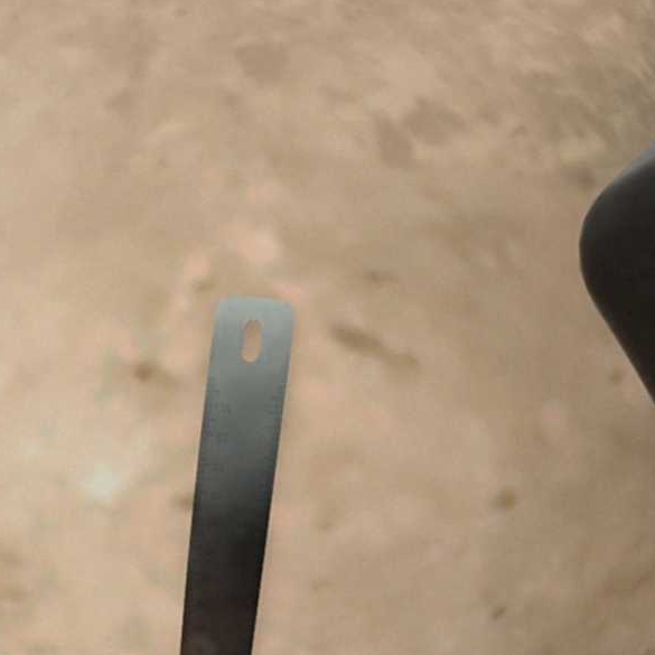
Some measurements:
**how far away is the surface at (215, 539) from the silver metal ruler at (228, 533)**
around 0.005 m

**Compute the norm of the vector from the surface at (208, 447) to the surface at (234, 380).**
around 0.025 m

**distance from camera to the silver metal ruler at (228, 533)?**
around 0.174 m

**Estimate the distance between the camera and the surface at (215, 539).**
around 0.173 m

